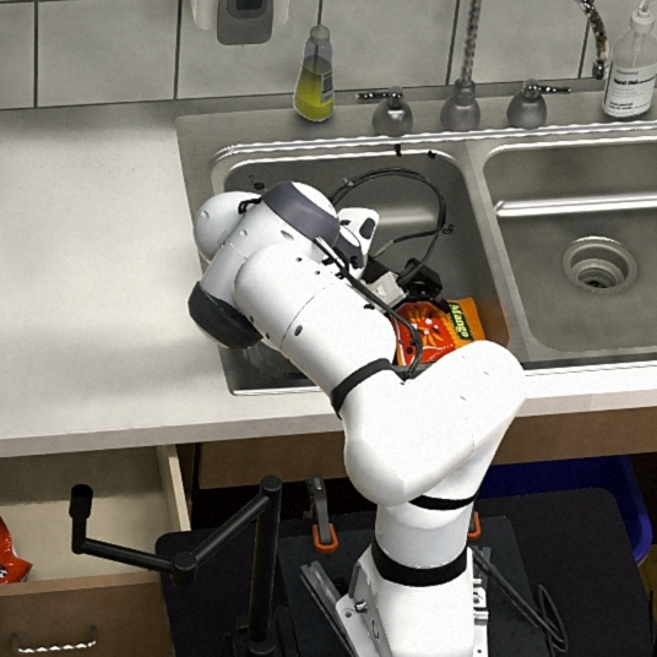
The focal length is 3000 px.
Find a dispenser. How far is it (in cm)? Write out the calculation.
Location: (249, 3)
Edges: (217, 3), (273, 3)
Size in the image = 273 - 217 = 56 px
Physical size ≈ 7.8 cm
Depth = focal length × physical size / size in the image = 3000 × 7.8 / 56 = 417.9 cm
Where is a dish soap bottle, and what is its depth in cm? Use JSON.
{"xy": [313, 69], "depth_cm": 429.1}
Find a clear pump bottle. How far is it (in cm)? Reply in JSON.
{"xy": [640, 75], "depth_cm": 437.6}
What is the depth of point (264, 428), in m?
3.958
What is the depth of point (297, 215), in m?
3.547
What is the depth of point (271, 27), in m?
4.154
